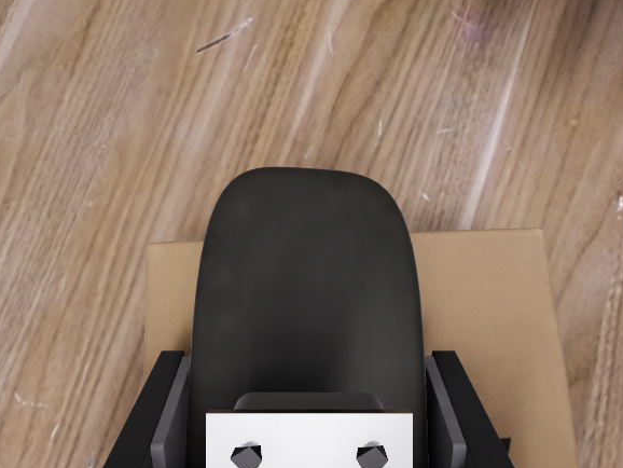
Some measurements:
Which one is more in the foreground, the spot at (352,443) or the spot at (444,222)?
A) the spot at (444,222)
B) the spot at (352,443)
B)
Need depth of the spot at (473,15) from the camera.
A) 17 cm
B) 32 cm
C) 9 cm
B)
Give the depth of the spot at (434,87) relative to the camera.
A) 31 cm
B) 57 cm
A)
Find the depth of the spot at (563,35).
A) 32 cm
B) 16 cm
A)
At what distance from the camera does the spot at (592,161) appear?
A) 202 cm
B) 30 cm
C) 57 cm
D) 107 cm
B)
